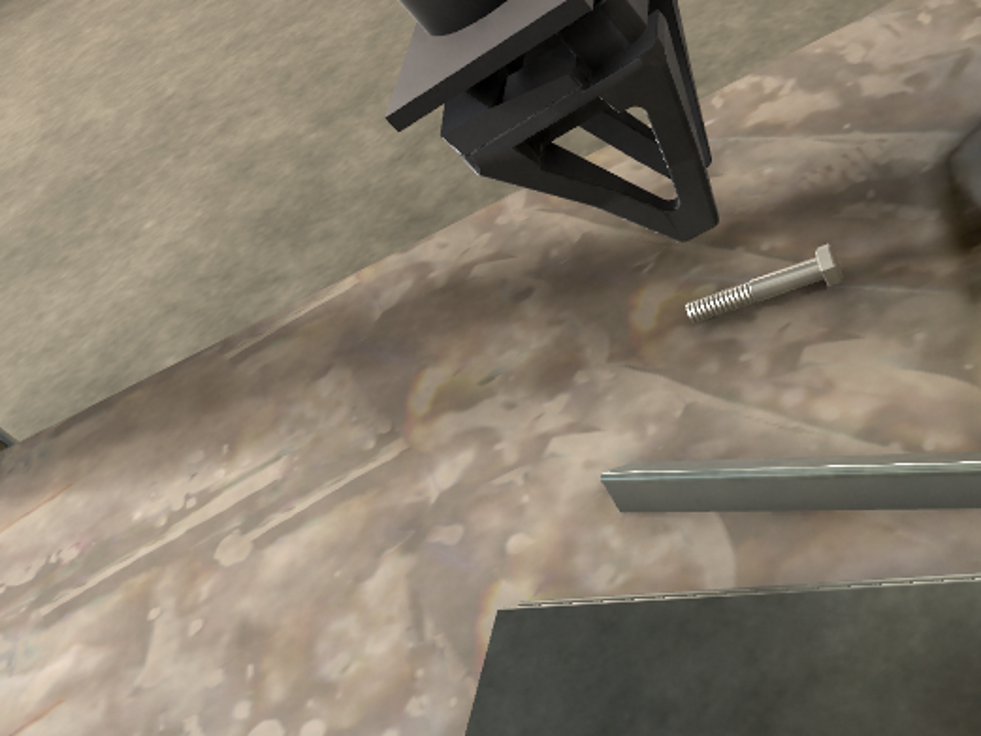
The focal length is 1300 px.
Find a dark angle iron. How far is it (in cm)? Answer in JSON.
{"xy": [812, 479], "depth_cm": 37.0}
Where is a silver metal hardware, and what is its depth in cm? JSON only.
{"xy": [725, 298], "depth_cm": 45.4}
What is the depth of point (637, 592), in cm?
38.8
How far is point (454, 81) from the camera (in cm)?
34.0
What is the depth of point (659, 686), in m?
0.321
